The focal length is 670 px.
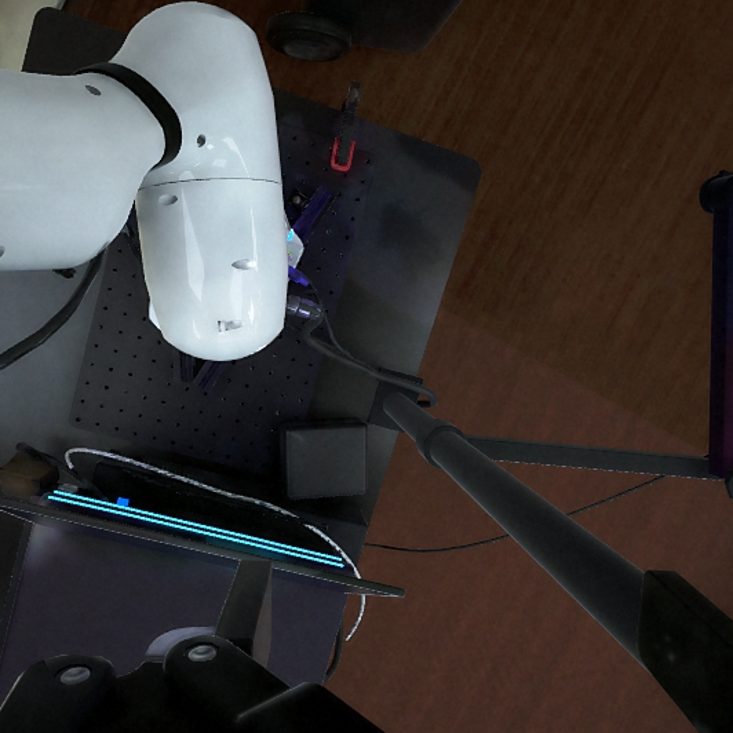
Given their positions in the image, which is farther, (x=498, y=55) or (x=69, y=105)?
(x=498, y=55)

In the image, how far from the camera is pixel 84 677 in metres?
0.098

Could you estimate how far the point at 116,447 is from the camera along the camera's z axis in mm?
895

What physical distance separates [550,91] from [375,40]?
47.8cm

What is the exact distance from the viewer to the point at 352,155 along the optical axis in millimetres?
876

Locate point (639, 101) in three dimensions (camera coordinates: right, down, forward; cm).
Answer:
(71.6, -69.5, 179.4)

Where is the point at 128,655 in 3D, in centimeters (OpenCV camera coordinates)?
(-27.8, 33.7, 75.8)

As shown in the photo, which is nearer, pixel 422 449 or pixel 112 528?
pixel 112 528

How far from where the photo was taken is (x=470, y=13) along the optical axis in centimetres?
170.1

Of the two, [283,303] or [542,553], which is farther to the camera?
[283,303]

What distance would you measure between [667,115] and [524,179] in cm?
42.5

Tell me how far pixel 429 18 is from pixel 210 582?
49.74 inches

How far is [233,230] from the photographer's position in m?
0.463

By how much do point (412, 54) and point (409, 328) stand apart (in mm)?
1047

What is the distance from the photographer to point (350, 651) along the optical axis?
184.3 centimetres

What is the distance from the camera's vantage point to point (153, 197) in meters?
0.463

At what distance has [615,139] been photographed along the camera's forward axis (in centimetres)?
179.5

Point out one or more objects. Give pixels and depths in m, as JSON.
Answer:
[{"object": "dark rectangular box", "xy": [314, 467], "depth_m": 0.876}, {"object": "clamp", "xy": [339, 160], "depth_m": 0.868}]
